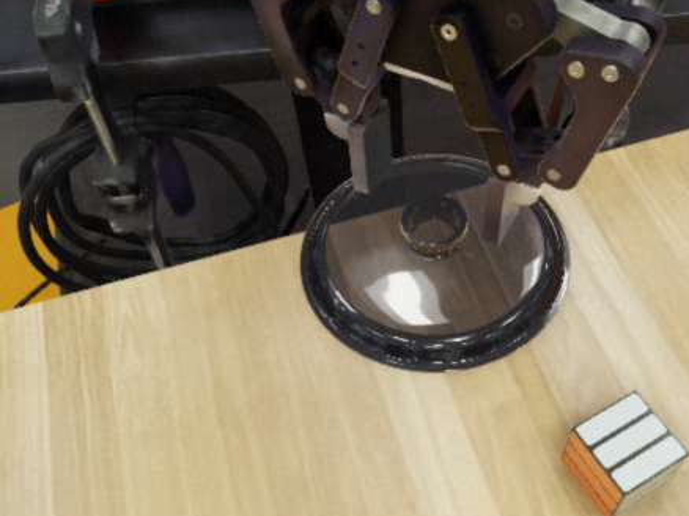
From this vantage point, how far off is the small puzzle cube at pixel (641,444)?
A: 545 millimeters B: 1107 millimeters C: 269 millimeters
C
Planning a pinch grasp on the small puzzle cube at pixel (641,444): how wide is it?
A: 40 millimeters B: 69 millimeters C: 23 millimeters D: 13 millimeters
A
